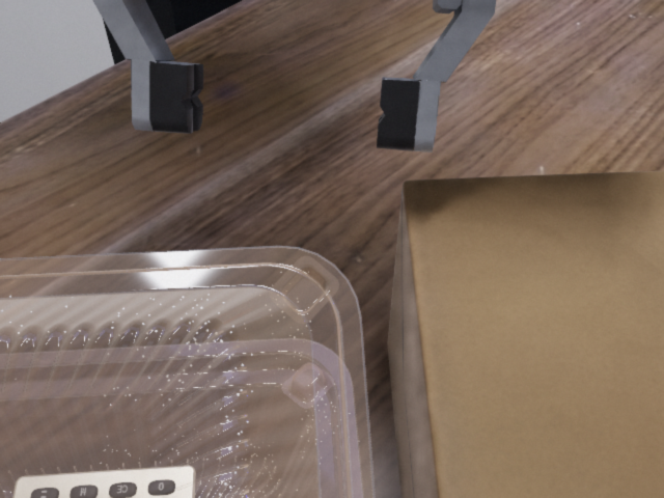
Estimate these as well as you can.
point (408,281) depth (from camera): 19.8 cm
point (158,249) depth (from camera): 30.5 cm
point (524,52) depth (from camera): 40.1 cm
point (453,344) depth (from camera): 17.0 cm
point (363,52) depth (from camera): 40.0 cm
point (287,84) depth (from camera): 38.1 cm
point (491,451) distance from lens: 15.2 cm
measured distance point (363,52) to point (524,52): 8.8 cm
